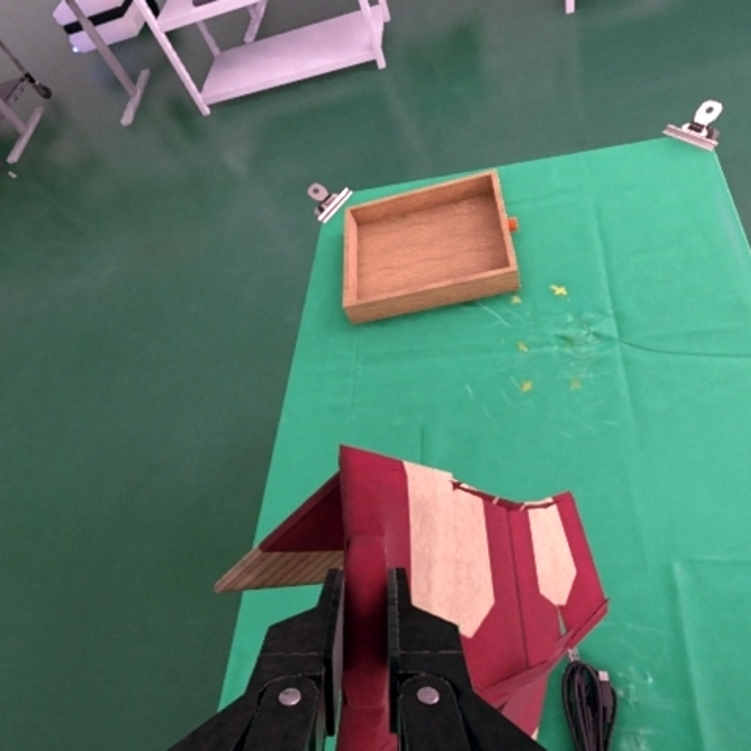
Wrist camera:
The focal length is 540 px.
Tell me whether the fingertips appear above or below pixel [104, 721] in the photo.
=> above
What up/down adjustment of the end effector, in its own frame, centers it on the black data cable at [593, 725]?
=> down 27.4 centimetres
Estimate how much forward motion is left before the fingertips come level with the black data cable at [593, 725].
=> 24.8 centimetres
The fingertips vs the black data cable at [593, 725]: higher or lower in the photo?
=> higher
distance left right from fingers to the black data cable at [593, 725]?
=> right 17.8 centimetres
